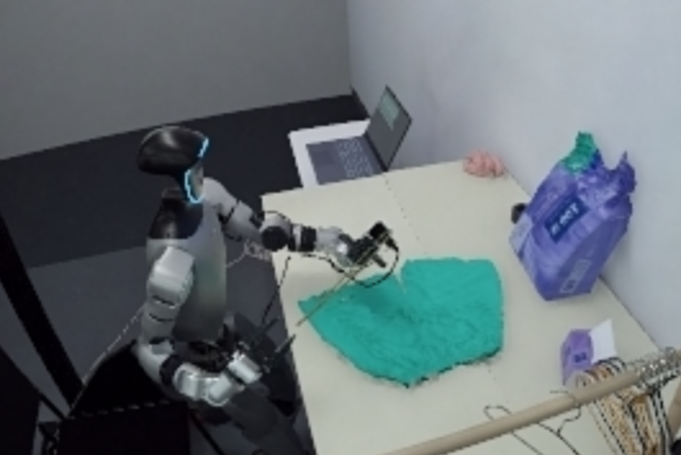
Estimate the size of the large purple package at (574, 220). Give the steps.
Real size: about 33.8 cm
Opposite edges: (534, 287), (607, 167)
Size in the image = sqrt((607 - 534)^2 + (287 - 167)^2) = 140 px
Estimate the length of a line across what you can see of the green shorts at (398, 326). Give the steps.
Real size: about 42.5 cm
Opposite edges: (334, 349), (503, 290)
Size in the image = sqrt((503 - 334)^2 + (349 - 290)^2) = 179 px
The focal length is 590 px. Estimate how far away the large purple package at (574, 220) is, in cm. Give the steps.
Depth = focal length * real size / size in the image = 590 * 33.8 / 140 = 142.4 cm
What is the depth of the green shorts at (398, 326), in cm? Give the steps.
Depth = focal length * real size / size in the image = 590 * 42.5 / 179 = 140.1 cm
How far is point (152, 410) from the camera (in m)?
1.487
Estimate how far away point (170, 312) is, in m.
1.037
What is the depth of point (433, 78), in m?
2.519
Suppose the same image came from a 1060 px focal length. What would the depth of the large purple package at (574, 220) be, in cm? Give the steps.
Depth = focal length * real size / size in the image = 1060 * 33.8 / 140 = 255.9 cm
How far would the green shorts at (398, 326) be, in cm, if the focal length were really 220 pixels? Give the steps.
Depth = focal length * real size / size in the image = 220 * 42.5 / 179 = 52.2 cm
